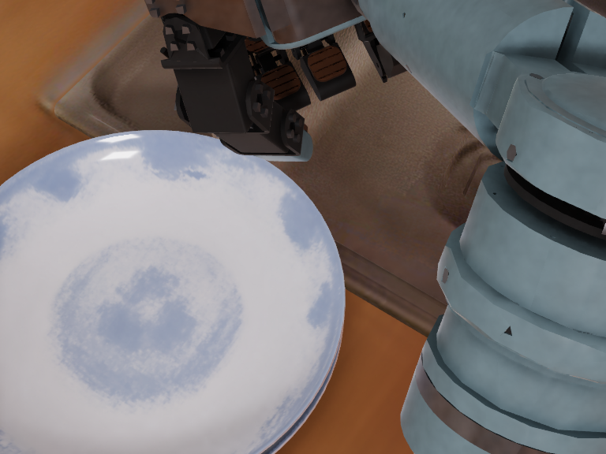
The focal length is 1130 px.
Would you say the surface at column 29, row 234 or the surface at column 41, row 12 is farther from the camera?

surface at column 41, row 12

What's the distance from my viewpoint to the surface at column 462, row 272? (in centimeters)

28.7

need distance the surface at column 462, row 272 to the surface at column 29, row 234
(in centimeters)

36.7

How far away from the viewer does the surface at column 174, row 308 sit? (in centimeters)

58.6

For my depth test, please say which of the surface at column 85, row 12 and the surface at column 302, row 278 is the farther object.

surface at column 85, row 12

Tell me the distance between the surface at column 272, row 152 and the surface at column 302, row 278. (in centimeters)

10.6

